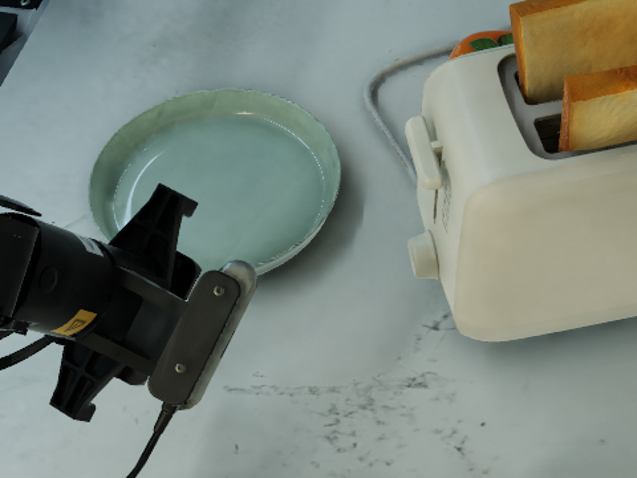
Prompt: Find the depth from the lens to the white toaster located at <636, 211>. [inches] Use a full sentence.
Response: Judging by eye, the white toaster located at <636, 211> is 33.8 in from the camera.

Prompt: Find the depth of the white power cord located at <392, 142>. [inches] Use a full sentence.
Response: Judging by eye, the white power cord located at <392, 142> is 42.5 in from the camera.

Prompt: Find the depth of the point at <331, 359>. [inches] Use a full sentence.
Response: Judging by eye, the point at <331, 359> is 38.0 in from the camera.

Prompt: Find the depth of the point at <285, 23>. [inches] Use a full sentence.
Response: Judging by eye, the point at <285, 23> is 46.6 in from the camera.

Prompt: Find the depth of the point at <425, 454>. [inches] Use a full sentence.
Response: Judging by eye, the point at <425, 454> is 35.9 in from the camera.

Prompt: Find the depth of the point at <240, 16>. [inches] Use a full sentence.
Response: Judging by eye, the point at <240, 16> is 46.9 in from the camera.

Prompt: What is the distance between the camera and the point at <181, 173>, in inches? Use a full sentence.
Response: The picture puts the point at <181, 173> at a depth of 42.4 in.

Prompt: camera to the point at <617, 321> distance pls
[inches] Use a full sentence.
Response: Along the camera's viewing axis, the point at <617, 321> is 38.0 in out.

